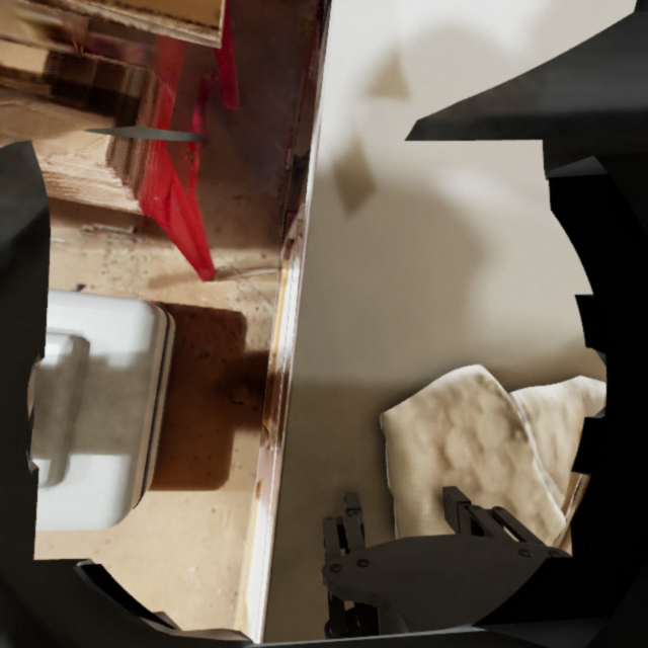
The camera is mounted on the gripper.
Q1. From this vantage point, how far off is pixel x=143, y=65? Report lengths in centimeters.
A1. about 29.7 cm

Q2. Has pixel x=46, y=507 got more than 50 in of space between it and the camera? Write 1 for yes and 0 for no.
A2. 0

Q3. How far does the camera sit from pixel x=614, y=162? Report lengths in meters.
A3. about 0.013 m

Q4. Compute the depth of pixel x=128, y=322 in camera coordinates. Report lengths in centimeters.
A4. about 70.4 cm

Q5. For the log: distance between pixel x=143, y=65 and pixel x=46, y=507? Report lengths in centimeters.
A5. about 78.8 cm

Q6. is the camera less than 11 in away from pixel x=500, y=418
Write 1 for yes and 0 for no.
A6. 1

